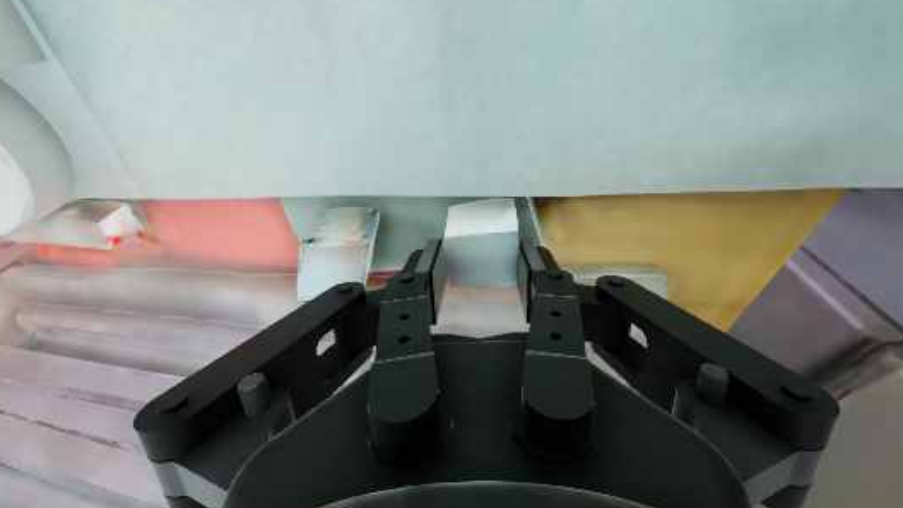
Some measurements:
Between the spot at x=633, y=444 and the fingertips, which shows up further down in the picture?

the spot at x=633, y=444

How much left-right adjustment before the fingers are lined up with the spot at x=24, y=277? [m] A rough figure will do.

left: 0.23

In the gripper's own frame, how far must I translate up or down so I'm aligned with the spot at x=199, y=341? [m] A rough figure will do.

down: 0.05

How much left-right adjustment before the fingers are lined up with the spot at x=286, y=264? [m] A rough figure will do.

left: 0.11

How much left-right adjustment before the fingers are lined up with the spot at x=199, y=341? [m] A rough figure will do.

left: 0.15

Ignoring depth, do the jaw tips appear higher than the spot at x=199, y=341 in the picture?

yes

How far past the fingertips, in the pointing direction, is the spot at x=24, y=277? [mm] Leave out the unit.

17

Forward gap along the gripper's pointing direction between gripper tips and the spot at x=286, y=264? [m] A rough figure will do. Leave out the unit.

0.03

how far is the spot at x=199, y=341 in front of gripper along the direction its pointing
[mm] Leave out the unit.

12

